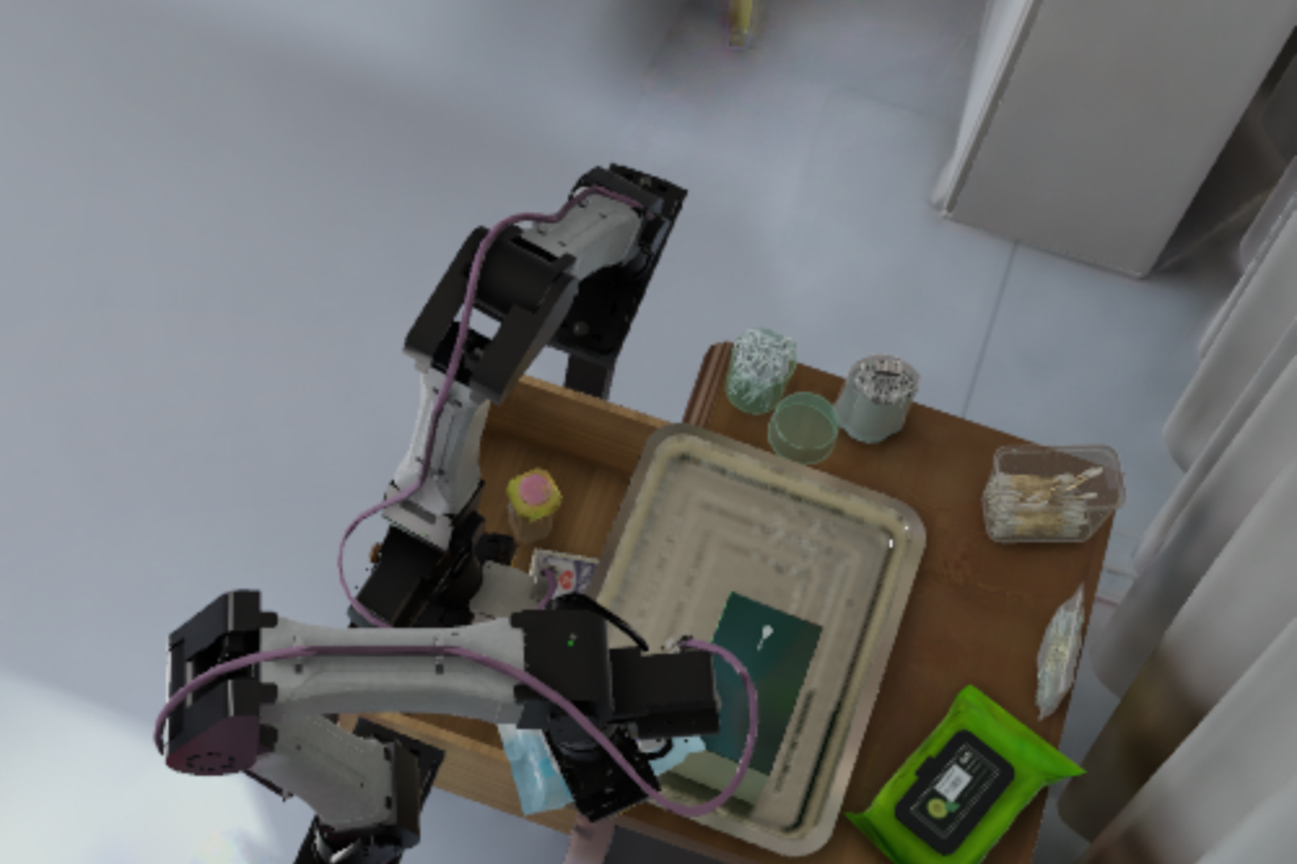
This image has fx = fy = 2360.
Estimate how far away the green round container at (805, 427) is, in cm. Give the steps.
Real span ≈ 6.0 cm
Opposite edges: (773, 417), (836, 438)
Apparent span = √((836 - 773)² + (438 - 417)²) = 66 px
Depth = focal length × real span / apparent span = 2360 × 6.0 / 66 = 214.5 cm
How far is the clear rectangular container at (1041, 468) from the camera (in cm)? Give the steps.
Real span ≈ 11.3 cm
Opposite edges: (996, 480), (1122, 475)
Apparent span = √((1122 - 996)² + (480 - 475)²) = 126 px
Depth = focal length × real span / apparent span = 2360 × 11.3 / 126 = 211.7 cm
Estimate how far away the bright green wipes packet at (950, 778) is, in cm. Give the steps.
Real span ≈ 9.8 cm
Opposite edges: (919, 747), (1004, 832)
Apparent span = √((1004 - 919)² + (832 - 747)²) = 120 px
Depth = focal length × real span / apparent span = 2360 × 9.8 / 120 = 192.7 cm
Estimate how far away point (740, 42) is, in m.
3.004
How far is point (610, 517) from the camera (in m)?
2.397
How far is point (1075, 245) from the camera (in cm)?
286.6
